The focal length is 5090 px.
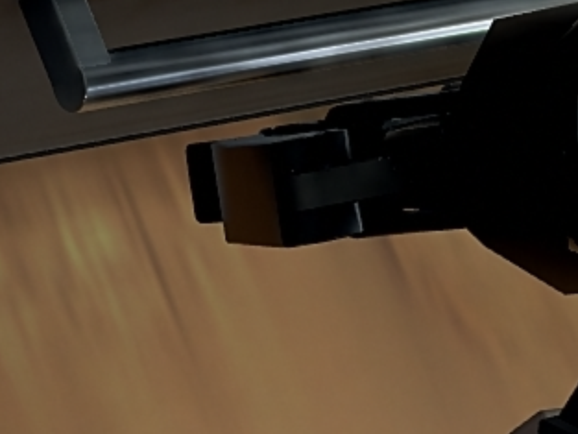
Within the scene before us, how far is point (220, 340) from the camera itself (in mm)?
2399

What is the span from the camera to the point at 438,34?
139.9 cm

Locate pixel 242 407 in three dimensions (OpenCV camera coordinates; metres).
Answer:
(-0.022, 0.089, 2.389)

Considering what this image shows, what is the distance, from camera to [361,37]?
4.532 feet

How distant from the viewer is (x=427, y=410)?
244.7 centimetres

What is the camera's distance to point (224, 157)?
129.9 cm

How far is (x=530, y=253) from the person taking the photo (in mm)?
1256

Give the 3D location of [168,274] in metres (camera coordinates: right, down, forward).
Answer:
(-0.057, 0.027, 2.399)

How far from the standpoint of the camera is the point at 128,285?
7.821ft

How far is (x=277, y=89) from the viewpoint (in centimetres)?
151.5

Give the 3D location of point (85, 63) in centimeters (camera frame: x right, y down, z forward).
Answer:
(-5.3, -4.0, 132.6)

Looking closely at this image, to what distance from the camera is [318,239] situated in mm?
1262
